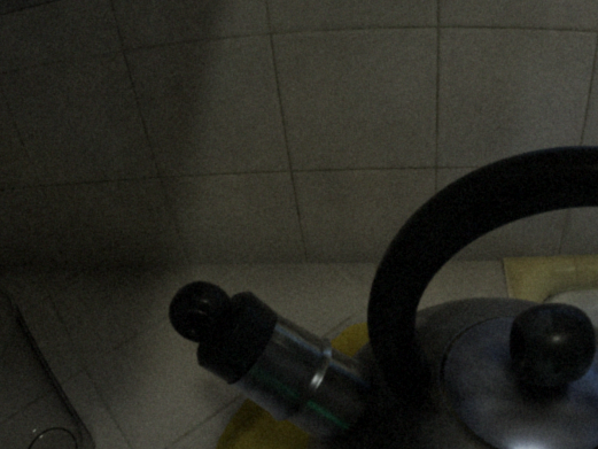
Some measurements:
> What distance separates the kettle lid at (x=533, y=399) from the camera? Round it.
7 inches
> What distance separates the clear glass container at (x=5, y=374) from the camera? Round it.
10 inches
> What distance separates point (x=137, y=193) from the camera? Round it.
18 inches
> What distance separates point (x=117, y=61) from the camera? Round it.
15 inches
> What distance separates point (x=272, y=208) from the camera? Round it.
17 inches
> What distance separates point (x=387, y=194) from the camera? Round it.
16 inches
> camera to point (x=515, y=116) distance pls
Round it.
14 inches
